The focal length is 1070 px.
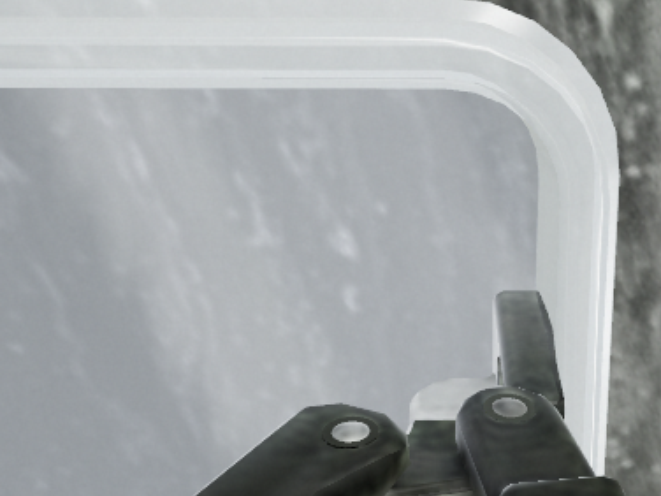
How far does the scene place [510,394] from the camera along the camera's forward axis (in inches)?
4.96

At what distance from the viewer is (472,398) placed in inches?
4.95

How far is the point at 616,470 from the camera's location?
193mm

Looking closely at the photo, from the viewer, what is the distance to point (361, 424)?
12.1cm

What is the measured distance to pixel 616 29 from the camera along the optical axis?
16.7 cm

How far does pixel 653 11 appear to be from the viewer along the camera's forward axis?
0.165 meters

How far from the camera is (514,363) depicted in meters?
0.141
